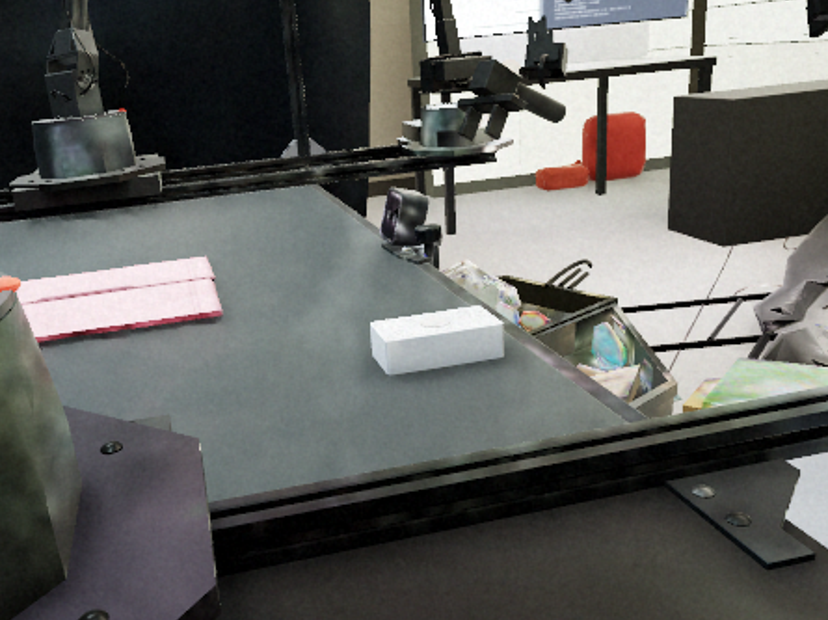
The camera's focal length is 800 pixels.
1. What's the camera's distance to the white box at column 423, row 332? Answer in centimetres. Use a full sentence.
Measured from the camera, the white box at column 423, row 332 is 44.5 cm away.
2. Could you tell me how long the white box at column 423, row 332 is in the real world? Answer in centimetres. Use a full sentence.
The true length of the white box at column 423, row 332, not its pixel size, is 7.4 cm.
